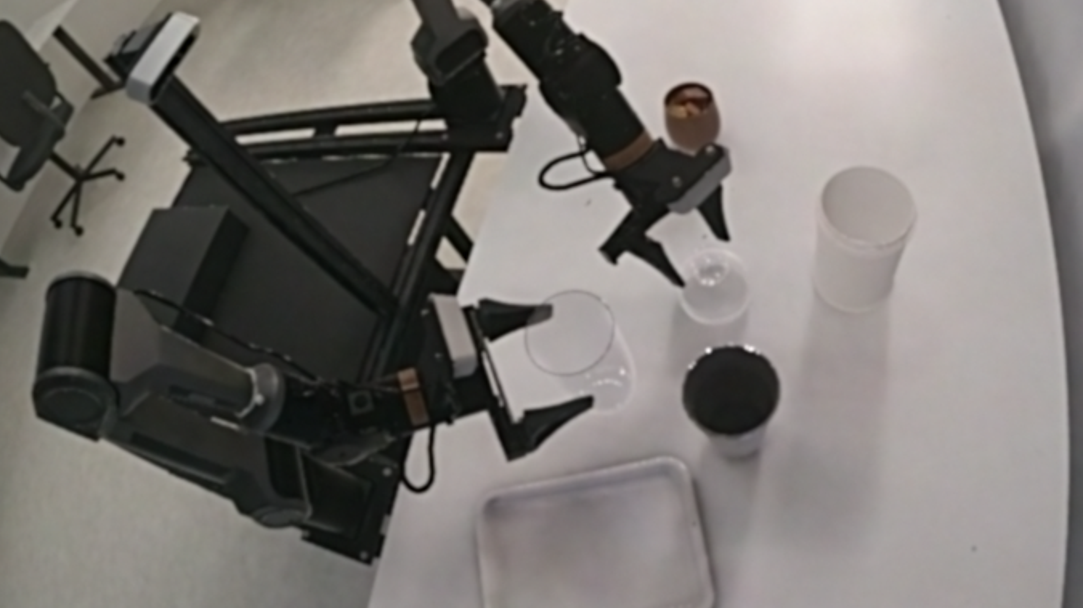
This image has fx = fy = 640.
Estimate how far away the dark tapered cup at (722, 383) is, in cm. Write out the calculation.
Physical size: about 9.0 cm
Edge pixels: (696, 357), (766, 428)
Apparent size = sqrt((766 - 696)^2 + (428 - 357)^2) = 100 px
Depth = focal length * physical size / apparent size = 640 * 9.0 / 100 = 57.6 cm
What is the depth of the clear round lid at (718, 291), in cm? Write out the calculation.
Physical size: about 8.5 cm
Edge pixels: (686, 259), (740, 313)
Apparent size = sqrt((740 - 686)^2 + (313 - 259)^2) = 76 px
Depth = focal length * physical size / apparent size = 640 * 8.5 / 76 = 71.6 cm
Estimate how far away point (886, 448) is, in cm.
61.3
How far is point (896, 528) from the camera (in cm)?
57.6
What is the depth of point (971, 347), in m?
0.634
